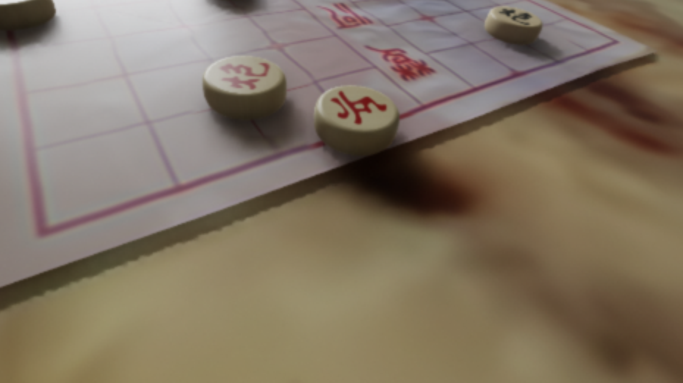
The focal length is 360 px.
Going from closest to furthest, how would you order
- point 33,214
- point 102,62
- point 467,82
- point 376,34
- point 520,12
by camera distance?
point 33,214 < point 102,62 < point 467,82 < point 376,34 < point 520,12

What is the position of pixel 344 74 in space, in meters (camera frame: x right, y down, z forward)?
(0.002, -0.079, 0.241)

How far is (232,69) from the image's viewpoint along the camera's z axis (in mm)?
201

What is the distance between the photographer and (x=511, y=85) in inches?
10.11

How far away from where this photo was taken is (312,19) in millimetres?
292

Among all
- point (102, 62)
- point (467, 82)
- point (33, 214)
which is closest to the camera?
point (33, 214)

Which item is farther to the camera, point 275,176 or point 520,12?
point 520,12

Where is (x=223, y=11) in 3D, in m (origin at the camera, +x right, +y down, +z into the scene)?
(-0.093, -0.144, 0.285)

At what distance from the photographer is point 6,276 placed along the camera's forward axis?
0.125m

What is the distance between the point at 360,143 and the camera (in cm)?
17.9

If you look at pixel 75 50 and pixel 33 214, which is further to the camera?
pixel 75 50

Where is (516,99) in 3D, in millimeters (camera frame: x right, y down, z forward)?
(118, -63, 245)

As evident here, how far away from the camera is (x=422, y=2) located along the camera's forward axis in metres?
0.347

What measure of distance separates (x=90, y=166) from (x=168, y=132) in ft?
0.123

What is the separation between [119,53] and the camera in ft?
0.743

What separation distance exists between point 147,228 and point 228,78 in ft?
0.303

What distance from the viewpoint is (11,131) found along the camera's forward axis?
0.171 m

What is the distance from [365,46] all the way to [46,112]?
20.2cm

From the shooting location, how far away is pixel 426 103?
22.9 centimetres

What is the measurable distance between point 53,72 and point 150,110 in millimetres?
68

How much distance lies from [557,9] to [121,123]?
421 millimetres

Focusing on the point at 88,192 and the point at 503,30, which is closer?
the point at 88,192

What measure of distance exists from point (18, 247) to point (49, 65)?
133 mm
